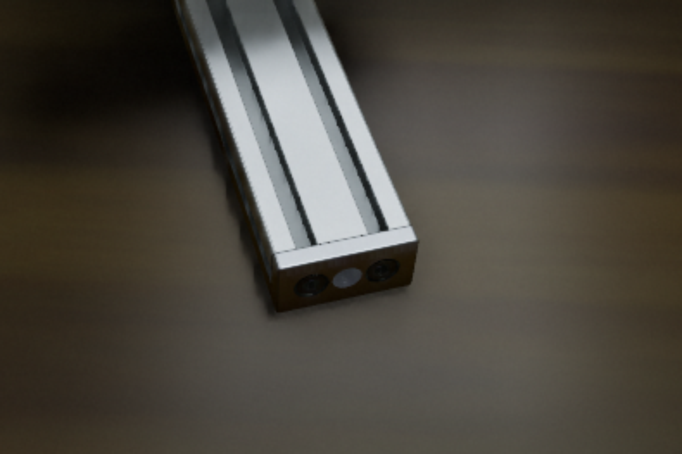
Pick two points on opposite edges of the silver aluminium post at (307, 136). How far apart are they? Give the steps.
Real span ≈ 6.4 cm
Edge pixels: (226, 164), (365, 117)
Span in the image = sqrt((365 - 226)^2 + (164 - 117)^2) = 147 px
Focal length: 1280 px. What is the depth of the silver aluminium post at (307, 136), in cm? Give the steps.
Depth = focal length * real span / span in the image = 1280 * 6.4 / 147 = 55.7 cm
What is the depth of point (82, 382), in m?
0.503
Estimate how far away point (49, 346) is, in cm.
51.3
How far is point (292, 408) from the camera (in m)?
0.499
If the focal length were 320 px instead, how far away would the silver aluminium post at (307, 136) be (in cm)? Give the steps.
Depth = focal length * real span / span in the image = 320 * 6.4 / 147 = 13.9 cm
